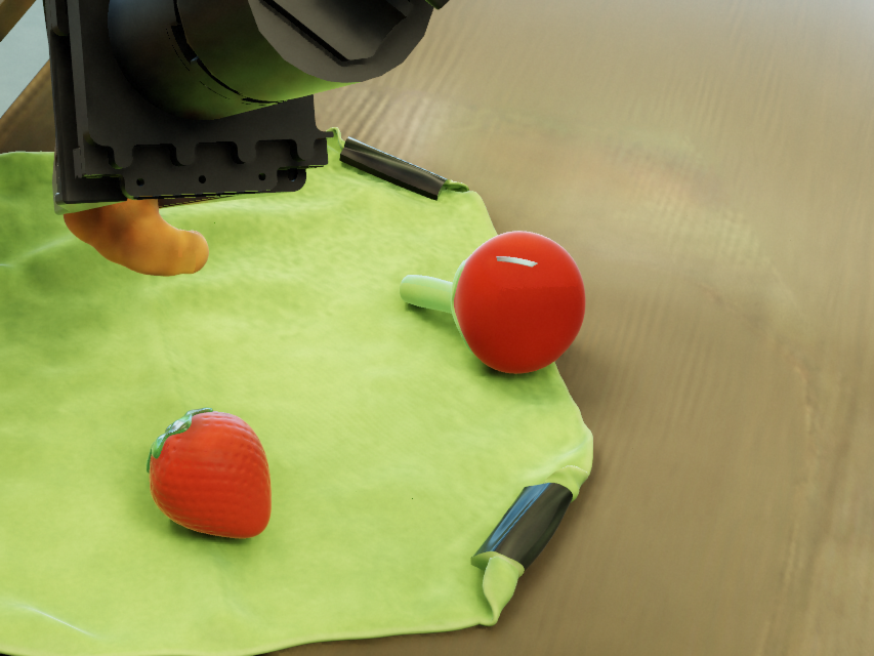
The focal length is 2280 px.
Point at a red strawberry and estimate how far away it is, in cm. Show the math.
Location: (192, 462)
Edges: (208, 407), (208, 534)
Apparent size = 534 - 407 = 127 px
Actual size ≈ 4.2 cm
Depth = focal length * actual size / apparent size = 2280 * 4.2 / 127 = 75.4 cm
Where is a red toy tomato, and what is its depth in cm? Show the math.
Location: (517, 312)
Edges: (464, 341), (545, 236)
Apparent size = sqrt((545 - 464)^2 + (341 - 236)^2) = 133 px
Actual size ≈ 4.9 cm
Depth = focal length * actual size / apparent size = 2280 * 4.9 / 133 = 84.0 cm
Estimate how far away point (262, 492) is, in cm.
75.8
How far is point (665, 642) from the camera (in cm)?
76.0
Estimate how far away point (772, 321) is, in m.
0.92
